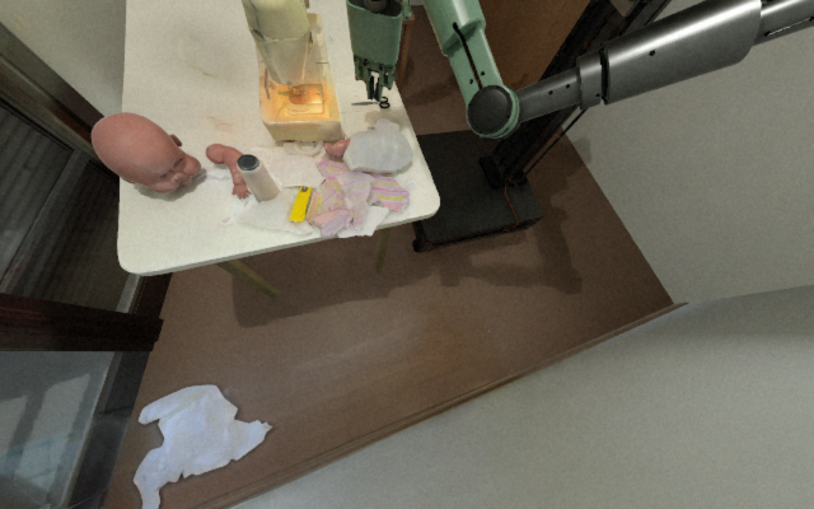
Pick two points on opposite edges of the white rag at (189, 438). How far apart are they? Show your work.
Actual size ≈ 32.7 cm
Endpoints: (164, 397), (209, 470)
Size in the image = √((209 - 164)² + (470 - 397)²) = 86 px
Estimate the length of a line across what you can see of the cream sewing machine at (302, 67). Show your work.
Actual size ≈ 17.2 cm
Endpoints: (259, 75), (329, 63)
Size in the image = √((329 - 259)² + (75 - 63)²) = 71 px
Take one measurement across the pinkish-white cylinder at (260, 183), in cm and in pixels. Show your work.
Actual size ≈ 10.1 cm
Endpoints: (244, 155), (270, 199)
Size in the image = √((270 - 244)² + (199 - 155)²) = 51 px
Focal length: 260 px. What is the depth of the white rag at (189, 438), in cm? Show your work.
Distance = focal length × actual size / size in the image = 260 × 32.7 / 86 = 98.9 cm
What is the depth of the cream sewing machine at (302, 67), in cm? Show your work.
Distance = focal length × actual size / size in the image = 260 × 17.2 / 71 = 63.0 cm
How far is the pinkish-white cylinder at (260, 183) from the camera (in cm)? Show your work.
Distance = focal length × actual size / size in the image = 260 × 10.1 / 51 = 51.5 cm
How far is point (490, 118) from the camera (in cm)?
36.2
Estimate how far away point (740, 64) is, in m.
1.123
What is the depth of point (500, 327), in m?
1.349
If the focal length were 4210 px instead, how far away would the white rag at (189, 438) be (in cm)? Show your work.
Distance = focal length × actual size / size in the image = 4210 × 32.7 / 86 = 1600.8 cm
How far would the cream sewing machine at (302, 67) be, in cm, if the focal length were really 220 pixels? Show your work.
Distance = focal length × actual size / size in the image = 220 × 17.2 / 71 = 53.3 cm
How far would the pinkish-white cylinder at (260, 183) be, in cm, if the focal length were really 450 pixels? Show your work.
Distance = focal length × actual size / size in the image = 450 × 10.1 / 51 = 89.1 cm
